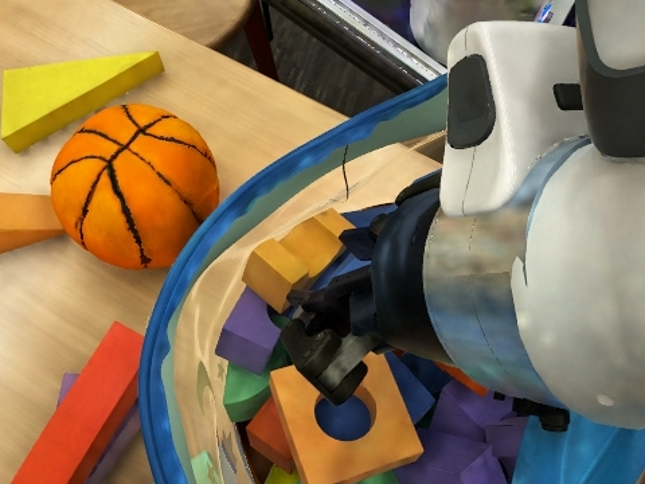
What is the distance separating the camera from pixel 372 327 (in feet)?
0.980

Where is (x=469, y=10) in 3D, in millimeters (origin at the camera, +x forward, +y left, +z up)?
(707, -149, 234)

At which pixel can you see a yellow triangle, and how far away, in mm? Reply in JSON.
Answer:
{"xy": [35, 100], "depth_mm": 640}

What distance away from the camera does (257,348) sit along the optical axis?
462 mm

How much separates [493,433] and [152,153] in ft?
1.047

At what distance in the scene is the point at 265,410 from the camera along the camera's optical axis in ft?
1.576

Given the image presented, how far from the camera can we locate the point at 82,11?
712 mm

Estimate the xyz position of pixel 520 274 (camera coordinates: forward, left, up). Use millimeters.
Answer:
(193, -54, -9)

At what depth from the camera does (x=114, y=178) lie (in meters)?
0.525

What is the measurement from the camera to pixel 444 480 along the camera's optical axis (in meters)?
0.425

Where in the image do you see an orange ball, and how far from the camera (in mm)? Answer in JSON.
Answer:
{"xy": [147, 200], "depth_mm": 527}

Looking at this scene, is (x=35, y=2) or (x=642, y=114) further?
(x=35, y=2)

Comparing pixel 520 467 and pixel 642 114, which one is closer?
pixel 642 114

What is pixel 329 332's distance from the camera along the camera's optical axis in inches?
12.20

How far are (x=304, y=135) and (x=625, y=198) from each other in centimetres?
50.8

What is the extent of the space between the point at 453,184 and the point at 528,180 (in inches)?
1.22

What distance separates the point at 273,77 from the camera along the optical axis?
1412mm

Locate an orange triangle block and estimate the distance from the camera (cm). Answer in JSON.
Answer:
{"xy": [15, 218], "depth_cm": 58.9}

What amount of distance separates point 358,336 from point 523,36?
0.143 metres

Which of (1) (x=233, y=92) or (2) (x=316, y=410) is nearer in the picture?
(2) (x=316, y=410)
